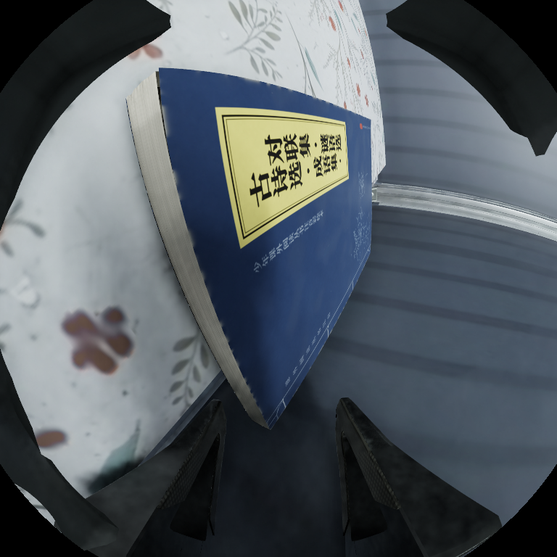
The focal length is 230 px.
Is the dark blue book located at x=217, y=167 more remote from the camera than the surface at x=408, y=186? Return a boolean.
false
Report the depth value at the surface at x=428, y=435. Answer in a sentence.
It's about 3.5 in away.
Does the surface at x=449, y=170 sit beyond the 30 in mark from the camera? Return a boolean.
false
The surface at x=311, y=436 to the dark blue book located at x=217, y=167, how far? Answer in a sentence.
My estimate is 5.3 in.
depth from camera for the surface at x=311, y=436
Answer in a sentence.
I'd say 4.3 in.
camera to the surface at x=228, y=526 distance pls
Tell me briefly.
About 2.7 in from the camera.
